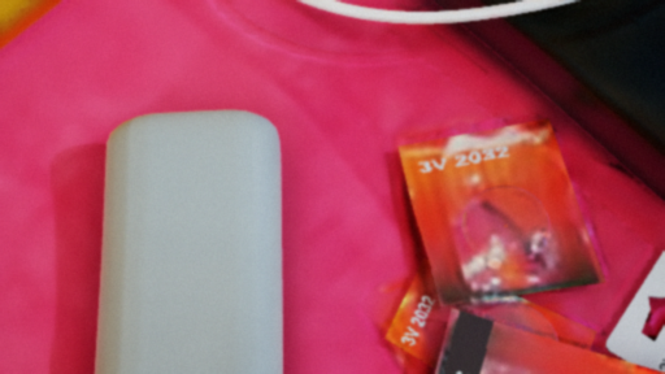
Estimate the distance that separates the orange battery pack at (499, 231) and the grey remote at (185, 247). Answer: about 8.3 cm
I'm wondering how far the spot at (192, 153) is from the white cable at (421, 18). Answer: about 7.4 cm
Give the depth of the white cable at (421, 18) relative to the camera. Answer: about 39.8 cm
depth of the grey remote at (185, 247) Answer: about 37.3 cm
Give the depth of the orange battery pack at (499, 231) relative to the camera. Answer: about 38.4 cm
